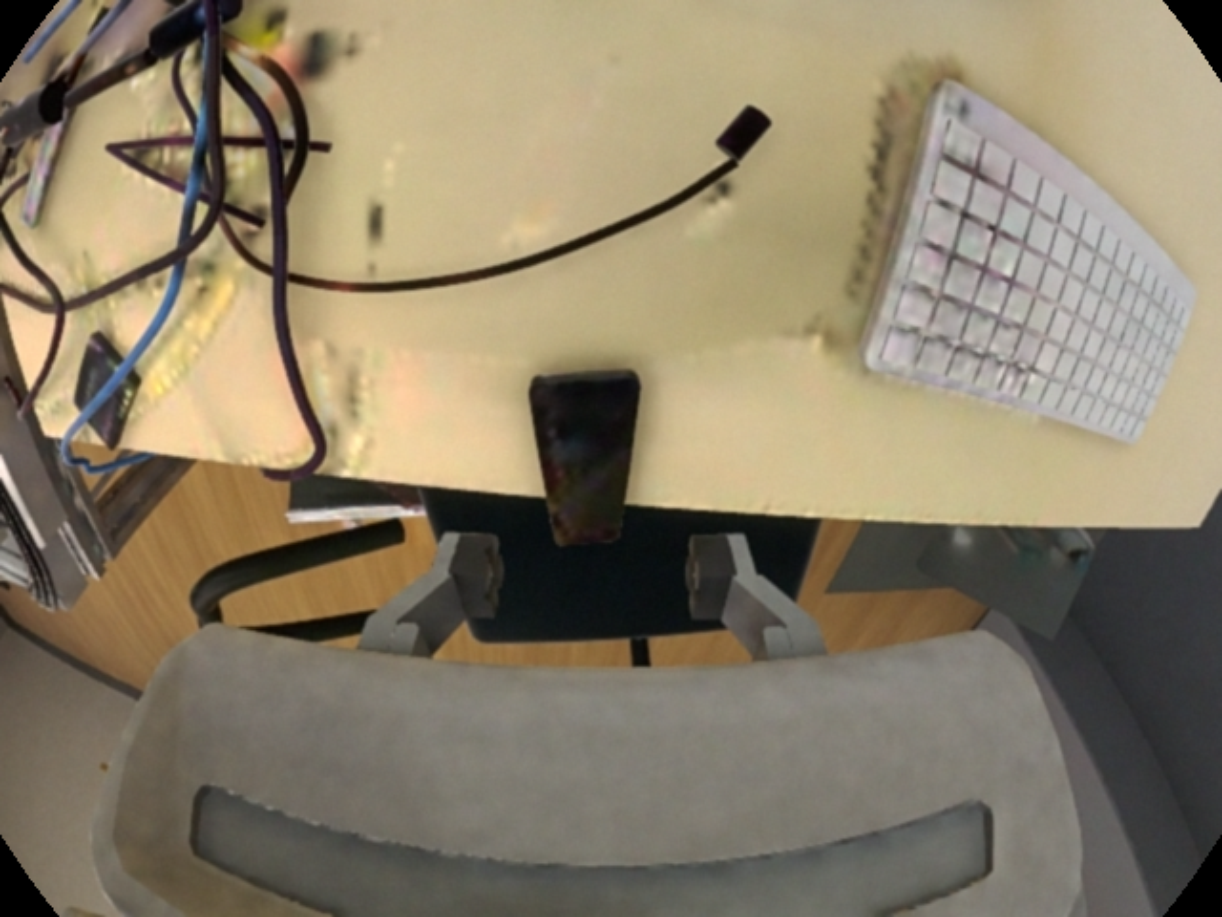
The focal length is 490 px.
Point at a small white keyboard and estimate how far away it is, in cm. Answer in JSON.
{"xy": [1053, 297], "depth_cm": 15.5}
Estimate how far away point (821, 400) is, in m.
0.197
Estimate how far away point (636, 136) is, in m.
0.139
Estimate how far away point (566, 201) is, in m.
0.151
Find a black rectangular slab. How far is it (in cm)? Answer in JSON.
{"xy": [598, 438], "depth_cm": 18.8}
